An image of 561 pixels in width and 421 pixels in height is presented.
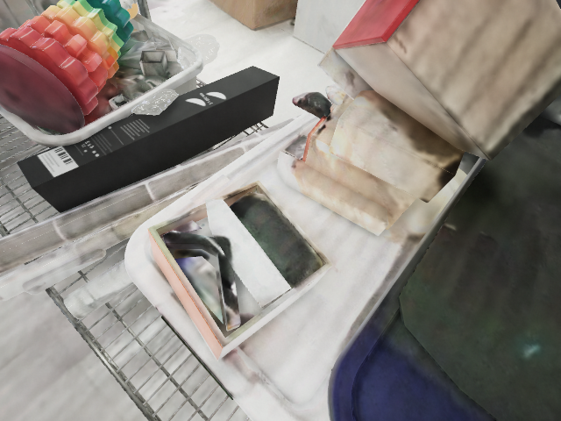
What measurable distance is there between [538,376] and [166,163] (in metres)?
0.60

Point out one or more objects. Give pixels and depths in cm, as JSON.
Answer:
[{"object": "beige package", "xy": [375, 177], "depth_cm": 32.9}, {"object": "small shallow tray", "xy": [163, 256], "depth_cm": 26.5}, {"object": "crumpled plastic bag", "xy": [159, 99], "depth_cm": 50.4}, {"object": "white strip", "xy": [271, 283], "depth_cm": 26.6}]

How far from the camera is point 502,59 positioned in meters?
0.20

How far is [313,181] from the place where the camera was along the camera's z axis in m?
0.38

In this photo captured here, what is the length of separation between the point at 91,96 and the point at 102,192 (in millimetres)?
162

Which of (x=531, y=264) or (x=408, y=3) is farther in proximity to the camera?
(x=531, y=264)

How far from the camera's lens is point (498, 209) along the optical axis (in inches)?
12.38

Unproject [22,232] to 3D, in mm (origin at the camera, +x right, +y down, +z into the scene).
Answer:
(-396, 34, 442)

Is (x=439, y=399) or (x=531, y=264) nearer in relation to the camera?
(x=439, y=399)

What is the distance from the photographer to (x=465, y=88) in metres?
0.21

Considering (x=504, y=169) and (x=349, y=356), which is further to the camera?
(x=504, y=169)

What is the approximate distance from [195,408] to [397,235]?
1.211ft

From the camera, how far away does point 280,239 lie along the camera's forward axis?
0.980 feet

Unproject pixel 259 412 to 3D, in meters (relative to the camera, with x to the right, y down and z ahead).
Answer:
(-0.019, 0.182, 0.260)

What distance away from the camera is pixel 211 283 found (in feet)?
0.88

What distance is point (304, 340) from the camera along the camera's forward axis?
0.31 metres

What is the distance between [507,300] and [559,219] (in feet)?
0.43

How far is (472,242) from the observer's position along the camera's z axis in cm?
29.1
